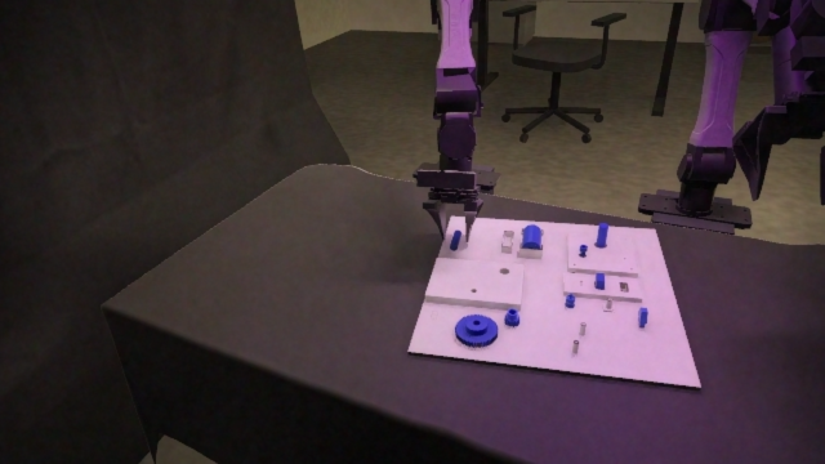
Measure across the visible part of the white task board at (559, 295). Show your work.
Actual span ~ 38.2 cm
Edges: (429, 279), (679, 310)
Span in pixels = sqrt((679 - 429)**2 + (310 - 279)**2) = 252 px
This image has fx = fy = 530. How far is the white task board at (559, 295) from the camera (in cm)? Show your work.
Distance = focal length * actual span / span in pixels = 530 * 38.2 / 252 = 80.3 cm
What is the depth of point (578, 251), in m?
0.927
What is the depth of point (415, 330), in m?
0.795
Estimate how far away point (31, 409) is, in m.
1.236
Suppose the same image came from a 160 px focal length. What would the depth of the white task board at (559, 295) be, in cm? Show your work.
Distance = focal length * actual span / span in pixels = 160 * 38.2 / 252 = 24.3 cm
